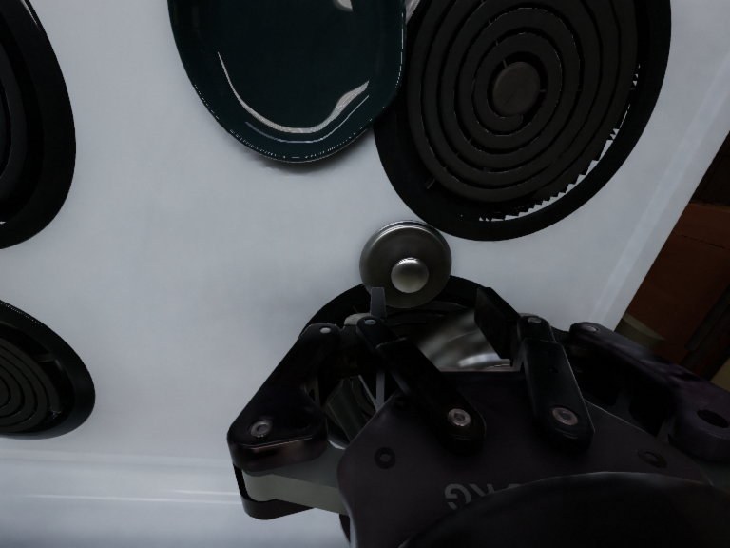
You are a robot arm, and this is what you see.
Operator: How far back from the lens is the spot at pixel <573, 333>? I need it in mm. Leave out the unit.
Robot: 115
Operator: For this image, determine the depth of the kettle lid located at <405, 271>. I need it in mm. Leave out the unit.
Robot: 213
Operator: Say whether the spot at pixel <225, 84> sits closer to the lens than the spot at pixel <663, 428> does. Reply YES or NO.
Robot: NO
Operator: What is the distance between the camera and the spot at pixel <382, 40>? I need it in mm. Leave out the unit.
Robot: 174
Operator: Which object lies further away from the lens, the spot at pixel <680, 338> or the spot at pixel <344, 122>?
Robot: spot at pixel <680, 338>
